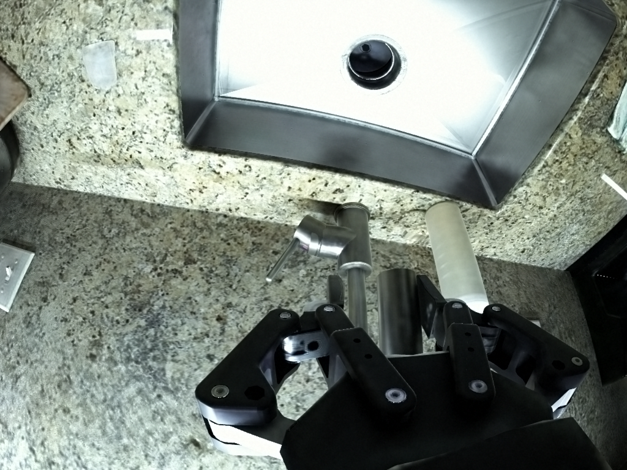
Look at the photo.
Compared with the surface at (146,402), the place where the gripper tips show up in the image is higher.
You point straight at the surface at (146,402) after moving 241 mm left and 192 mm down.
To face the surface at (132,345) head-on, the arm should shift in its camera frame down.
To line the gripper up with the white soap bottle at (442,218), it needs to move 147 mm right.
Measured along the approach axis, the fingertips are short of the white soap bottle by 243 mm.
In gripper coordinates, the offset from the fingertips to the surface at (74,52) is 349 mm left, 240 mm up and 117 mm forward.
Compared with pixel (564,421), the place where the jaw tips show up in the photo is higher.
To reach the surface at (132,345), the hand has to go left.
